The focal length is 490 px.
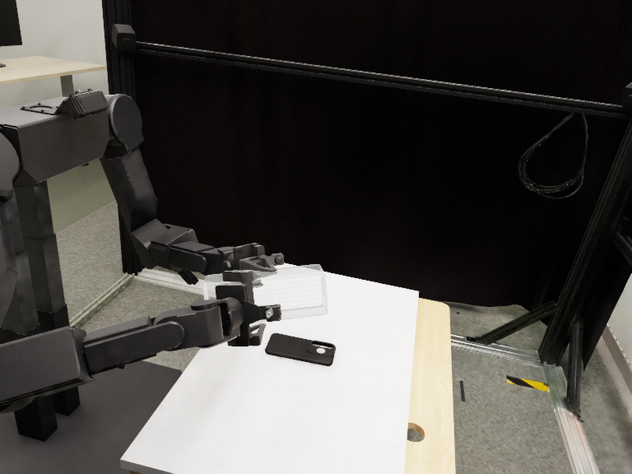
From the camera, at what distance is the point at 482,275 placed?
96.30 inches

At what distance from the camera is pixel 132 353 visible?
2.528 feet

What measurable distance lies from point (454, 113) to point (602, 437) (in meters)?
1.388

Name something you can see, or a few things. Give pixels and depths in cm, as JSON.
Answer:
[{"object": "black phone case", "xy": [284, 344], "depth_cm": 118.5}]

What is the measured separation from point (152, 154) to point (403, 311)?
1.546m

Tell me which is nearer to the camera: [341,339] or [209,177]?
[341,339]

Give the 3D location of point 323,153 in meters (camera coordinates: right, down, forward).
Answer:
(0.035, -0.377, 2.206)

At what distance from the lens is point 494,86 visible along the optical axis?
6.369 ft

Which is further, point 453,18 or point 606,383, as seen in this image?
point 606,383

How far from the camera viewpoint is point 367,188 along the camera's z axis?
2279 millimetres

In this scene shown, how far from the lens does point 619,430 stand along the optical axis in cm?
191.4

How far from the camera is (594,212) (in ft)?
6.308

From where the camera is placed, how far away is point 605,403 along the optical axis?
2047 mm

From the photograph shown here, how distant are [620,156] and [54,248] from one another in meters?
1.874

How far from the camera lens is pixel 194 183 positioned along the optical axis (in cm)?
239.7

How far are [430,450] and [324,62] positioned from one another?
5.078ft

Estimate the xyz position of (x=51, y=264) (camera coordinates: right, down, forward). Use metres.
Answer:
(-0.649, 0.068, 1.200)

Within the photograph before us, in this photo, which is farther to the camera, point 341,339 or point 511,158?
point 511,158
